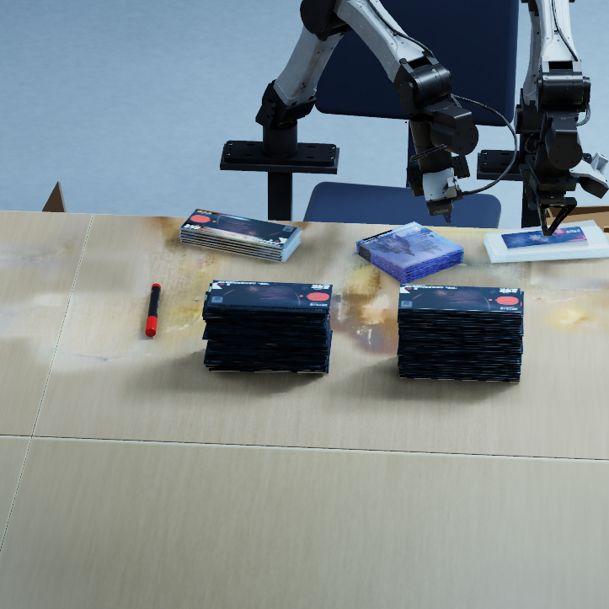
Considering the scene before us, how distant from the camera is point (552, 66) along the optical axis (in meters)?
4.719

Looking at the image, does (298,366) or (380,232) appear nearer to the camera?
(298,366)

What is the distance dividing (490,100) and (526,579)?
1737 millimetres

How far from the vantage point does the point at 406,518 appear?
419.8cm

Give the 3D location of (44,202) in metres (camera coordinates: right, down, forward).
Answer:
(-0.594, -0.232, 6.528)

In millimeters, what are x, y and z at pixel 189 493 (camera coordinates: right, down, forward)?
(-170, 280, 4253)

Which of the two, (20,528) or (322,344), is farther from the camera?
(322,344)

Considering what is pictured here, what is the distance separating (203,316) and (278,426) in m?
0.221

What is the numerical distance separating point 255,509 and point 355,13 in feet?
3.188

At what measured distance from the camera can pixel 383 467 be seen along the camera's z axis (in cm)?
431.3

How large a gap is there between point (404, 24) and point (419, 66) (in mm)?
859

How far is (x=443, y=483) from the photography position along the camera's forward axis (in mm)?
4277

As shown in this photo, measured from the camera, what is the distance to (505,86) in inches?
220.34

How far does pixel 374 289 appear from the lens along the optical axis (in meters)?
4.764

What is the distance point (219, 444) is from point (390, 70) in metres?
0.749

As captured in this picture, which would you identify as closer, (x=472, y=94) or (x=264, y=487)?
(x=264, y=487)

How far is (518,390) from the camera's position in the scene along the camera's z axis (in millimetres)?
4498

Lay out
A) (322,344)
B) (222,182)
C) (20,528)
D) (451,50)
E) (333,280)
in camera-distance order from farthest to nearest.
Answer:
1. (222,182)
2. (451,50)
3. (333,280)
4. (322,344)
5. (20,528)

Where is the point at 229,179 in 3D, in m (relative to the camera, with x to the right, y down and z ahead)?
(-0.174, -0.289, 6.624)

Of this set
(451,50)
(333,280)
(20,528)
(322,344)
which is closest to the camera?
(20,528)

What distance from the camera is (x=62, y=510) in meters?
4.213

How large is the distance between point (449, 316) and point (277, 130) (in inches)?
29.60

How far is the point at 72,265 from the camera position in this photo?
4.829m
